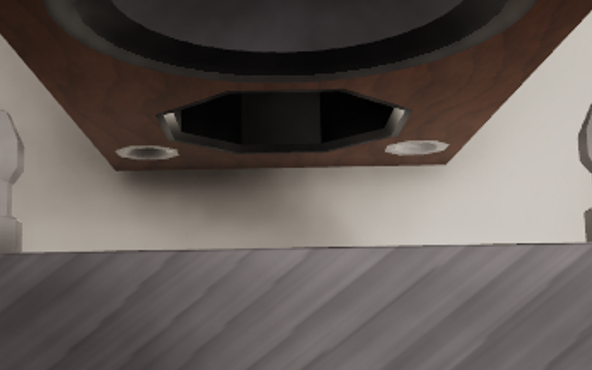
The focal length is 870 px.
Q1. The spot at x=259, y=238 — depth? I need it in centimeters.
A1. About 21.8 cm

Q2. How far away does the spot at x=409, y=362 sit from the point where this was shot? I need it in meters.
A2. About 0.071 m

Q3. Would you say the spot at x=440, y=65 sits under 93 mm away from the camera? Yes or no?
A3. No

